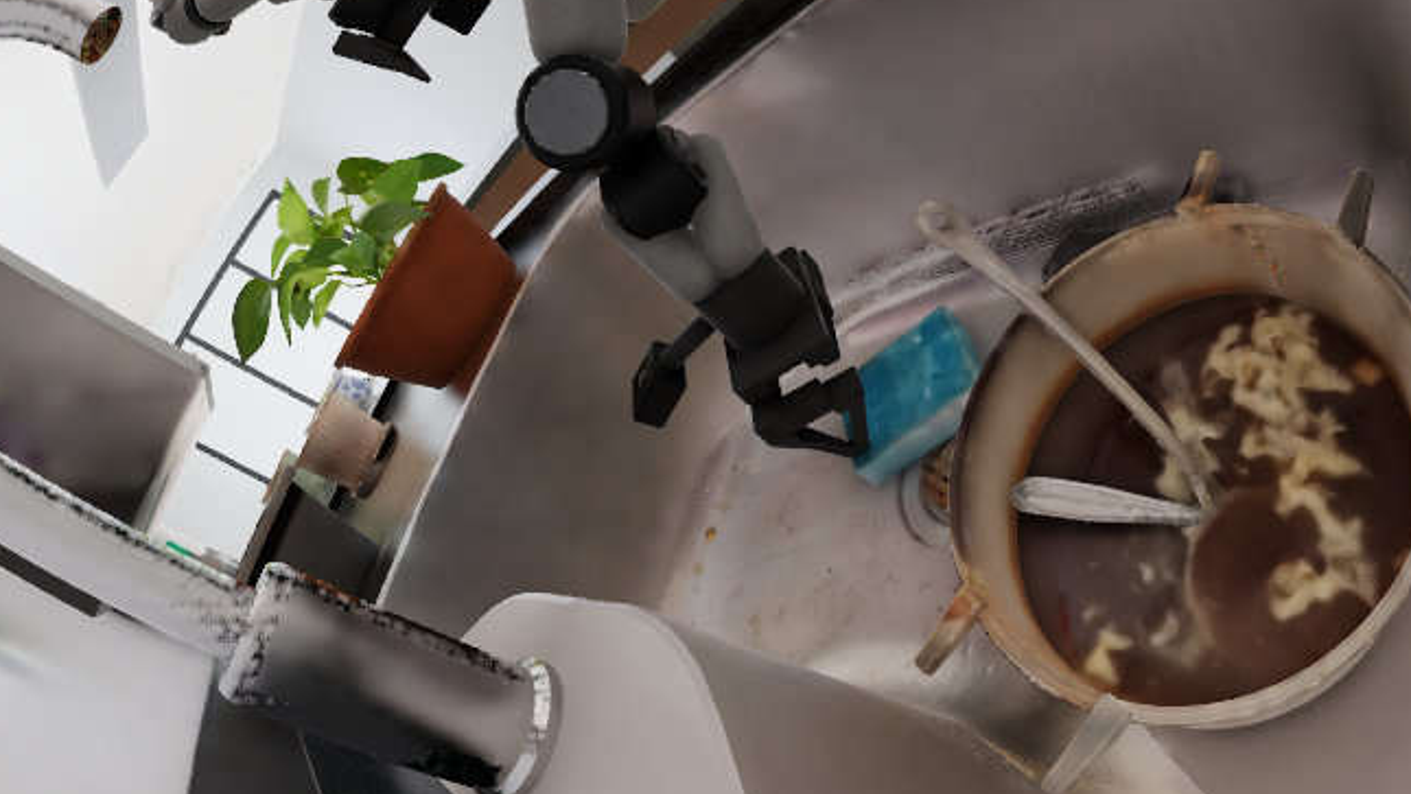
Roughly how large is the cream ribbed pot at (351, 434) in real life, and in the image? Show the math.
Actual size ≈ 8.9 cm
Opposite edges: (331, 480), (367, 413)
Size in the image = √((367 - 331)² + (480 - 413)²) = 76 px
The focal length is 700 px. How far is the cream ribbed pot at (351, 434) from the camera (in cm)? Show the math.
Depth = focal length × actual size / size in the image = 700 × 8.9 / 76 = 82.0 cm
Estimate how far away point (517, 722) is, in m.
0.207
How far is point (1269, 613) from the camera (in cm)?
17.9
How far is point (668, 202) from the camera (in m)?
0.361
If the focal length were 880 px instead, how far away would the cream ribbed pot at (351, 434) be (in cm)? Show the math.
Depth = focal length × actual size / size in the image = 880 × 8.9 / 76 = 103.1 cm
